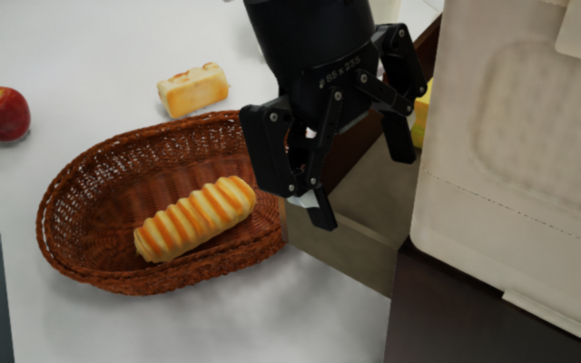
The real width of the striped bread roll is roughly 2.4 in.
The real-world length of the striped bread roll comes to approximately 6.1 in.
